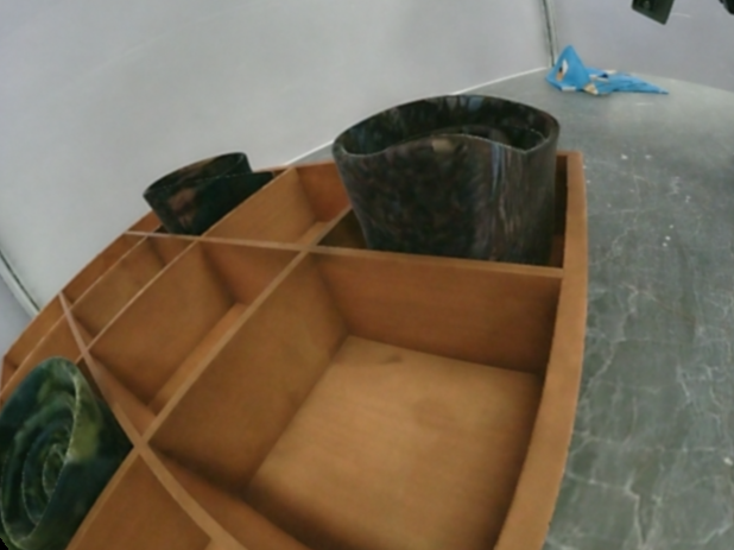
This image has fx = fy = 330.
What's the straight distance from the point at <120, 221> over to the blue patterned cloth at <569, 65>, in centimetres?
~70.4 centimetres

Tell me how far into the scene the blue patterned cloth at <569, 65> sits, measured from the camera. (Unit: centimetres)
~39.7 centimetres

Please give distance of the point at <583, 295> from the dark coiled strip at <426, 162>. (Unit: centimetres)
~4.7 centimetres

How far does the dark coiled strip at <426, 162> lie from the point of view of this shot, in centimetres?
~6.8 centimetres

Depth of the point at <120, 221> from the viewer, in centimetres?
~35.2 centimetres

